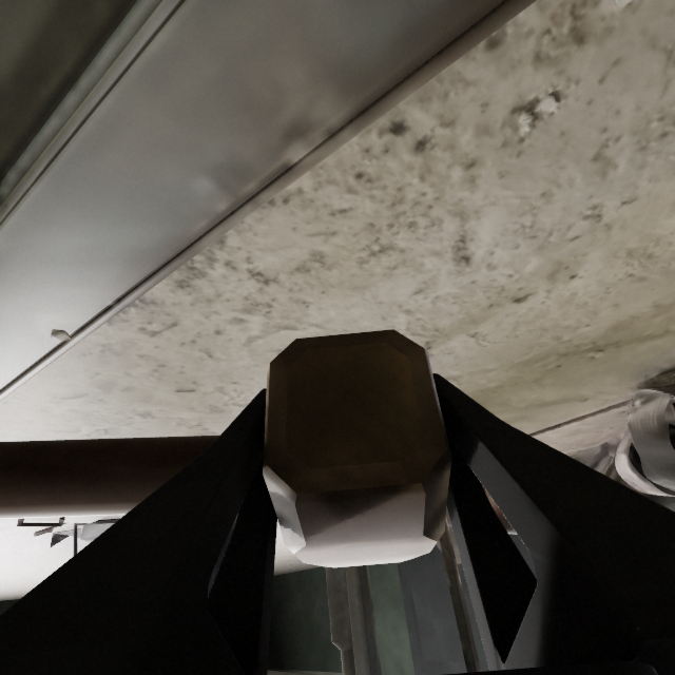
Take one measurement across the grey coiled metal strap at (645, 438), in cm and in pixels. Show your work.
Physical span ≈ 9.0 cm
Endpoints: (632, 438), (669, 438)
Apparent span = 669 - 632 = 37 px
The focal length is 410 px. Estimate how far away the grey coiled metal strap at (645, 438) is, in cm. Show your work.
Depth = focal length × physical span / apparent span = 410 × 9.0 / 37 = 99.7 cm
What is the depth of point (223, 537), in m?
0.068
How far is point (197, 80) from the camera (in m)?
0.114
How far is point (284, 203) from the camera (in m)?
0.374
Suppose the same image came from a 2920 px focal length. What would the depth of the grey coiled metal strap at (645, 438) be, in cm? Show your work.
Depth = focal length × physical span / apparent span = 2920 × 9.0 / 37 = 710.3 cm
